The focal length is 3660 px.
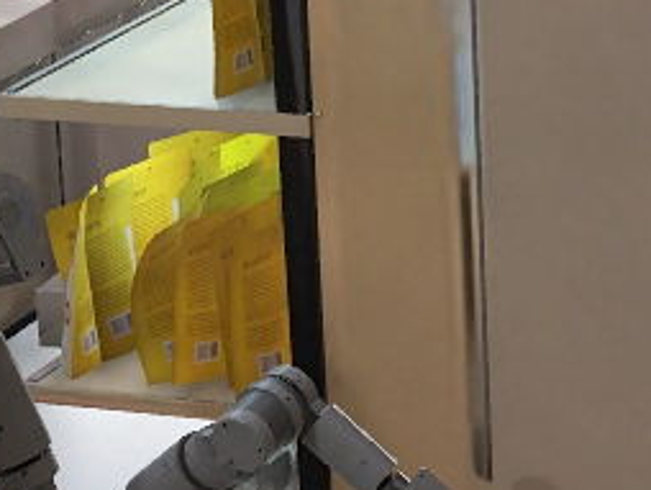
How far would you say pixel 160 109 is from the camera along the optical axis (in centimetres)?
385.4

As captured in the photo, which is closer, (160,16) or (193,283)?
(193,283)

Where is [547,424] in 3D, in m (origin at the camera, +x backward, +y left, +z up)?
(-3.794, -0.230, -0.186)

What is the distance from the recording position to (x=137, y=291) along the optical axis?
3.955 m

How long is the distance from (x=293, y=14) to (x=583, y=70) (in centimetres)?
31.3

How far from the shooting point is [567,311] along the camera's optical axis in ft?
12.295

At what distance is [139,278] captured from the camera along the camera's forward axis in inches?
155.44

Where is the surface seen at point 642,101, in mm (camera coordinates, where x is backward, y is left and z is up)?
(-3648, -316, 143)

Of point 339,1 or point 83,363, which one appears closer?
point 339,1

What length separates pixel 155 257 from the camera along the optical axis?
395.4 cm

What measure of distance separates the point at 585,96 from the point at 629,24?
0.296 feet

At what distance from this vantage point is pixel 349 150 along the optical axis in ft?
12.440

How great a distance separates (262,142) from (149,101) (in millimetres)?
466

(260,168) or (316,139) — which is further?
(260,168)

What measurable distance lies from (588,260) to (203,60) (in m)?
0.552

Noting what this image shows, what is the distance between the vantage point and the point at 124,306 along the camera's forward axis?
4086mm

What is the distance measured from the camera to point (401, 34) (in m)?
3.731

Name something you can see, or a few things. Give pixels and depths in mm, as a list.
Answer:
- yellow snack packet (239, 6): 3863 mm
